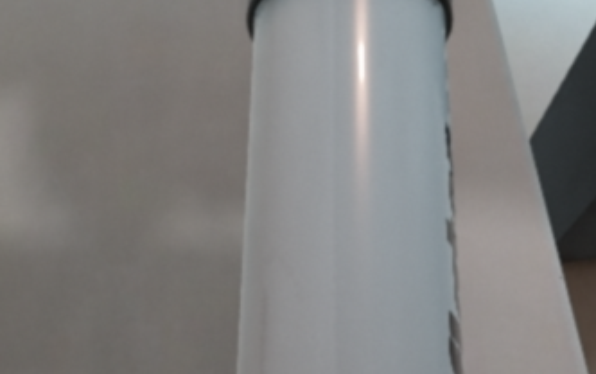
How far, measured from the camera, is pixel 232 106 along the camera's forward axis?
21.6 cm

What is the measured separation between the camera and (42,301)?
194 mm

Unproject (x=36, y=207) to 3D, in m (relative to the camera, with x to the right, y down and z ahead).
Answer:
(-0.066, 0.005, 0.204)

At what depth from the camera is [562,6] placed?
116.2 cm

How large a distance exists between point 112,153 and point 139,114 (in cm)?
1.3

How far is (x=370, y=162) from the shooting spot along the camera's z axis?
0.377 ft

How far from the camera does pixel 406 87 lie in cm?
12.2

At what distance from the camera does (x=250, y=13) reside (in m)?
0.14

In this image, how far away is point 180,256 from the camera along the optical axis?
0.652 feet

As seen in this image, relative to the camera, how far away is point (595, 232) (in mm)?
896

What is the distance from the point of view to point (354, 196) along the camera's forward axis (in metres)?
0.11

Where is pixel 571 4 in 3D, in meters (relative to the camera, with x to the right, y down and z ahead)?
(0.411, -0.272, 1.163)

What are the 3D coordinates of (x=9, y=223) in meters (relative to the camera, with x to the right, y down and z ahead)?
(-0.072, 0.009, 0.203)
